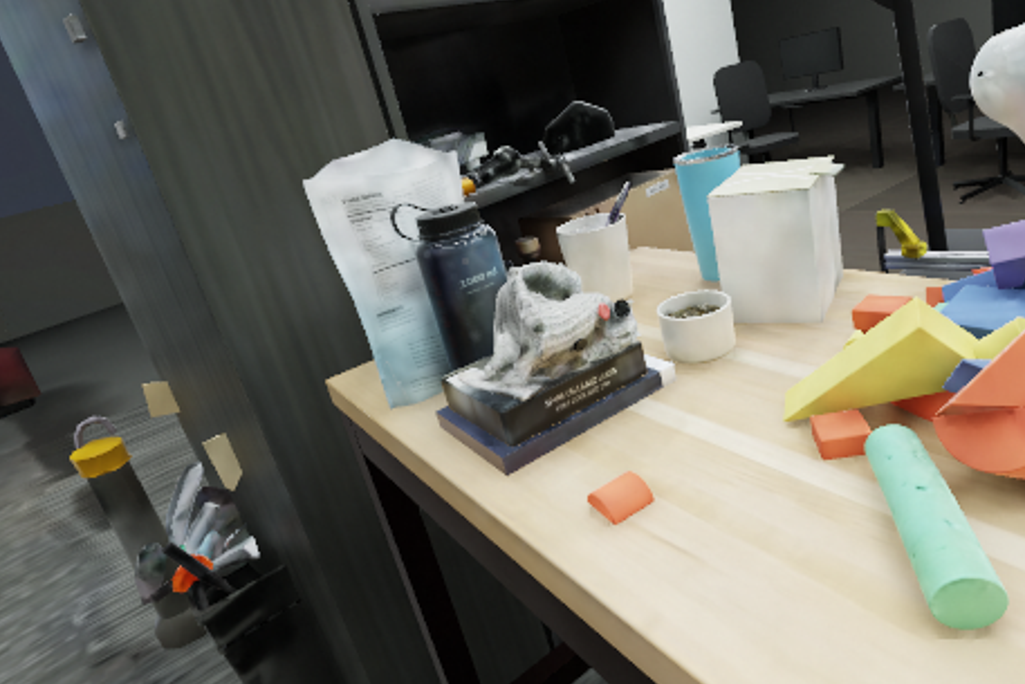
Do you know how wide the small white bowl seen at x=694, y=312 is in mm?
76

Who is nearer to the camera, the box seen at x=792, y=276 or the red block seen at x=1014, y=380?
red block

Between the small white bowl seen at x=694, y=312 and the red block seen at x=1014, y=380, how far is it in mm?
366

